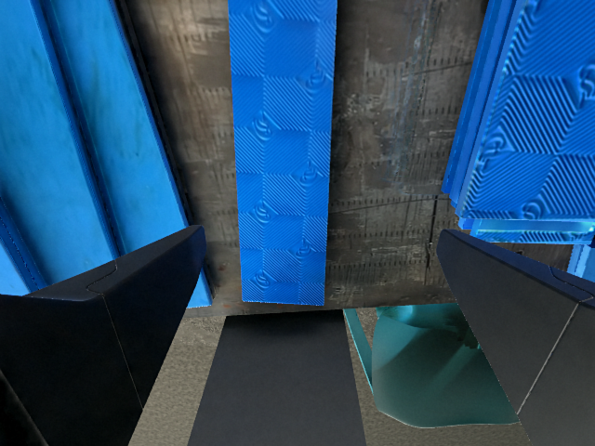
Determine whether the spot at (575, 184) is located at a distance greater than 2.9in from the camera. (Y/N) Y.
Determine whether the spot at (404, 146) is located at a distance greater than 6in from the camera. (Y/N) Y.
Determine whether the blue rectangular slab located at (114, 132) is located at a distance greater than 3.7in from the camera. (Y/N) Y.
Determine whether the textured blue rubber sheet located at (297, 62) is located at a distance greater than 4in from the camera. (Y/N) Y.
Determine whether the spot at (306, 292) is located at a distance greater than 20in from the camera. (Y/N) N.
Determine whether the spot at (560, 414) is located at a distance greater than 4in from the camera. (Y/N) N.
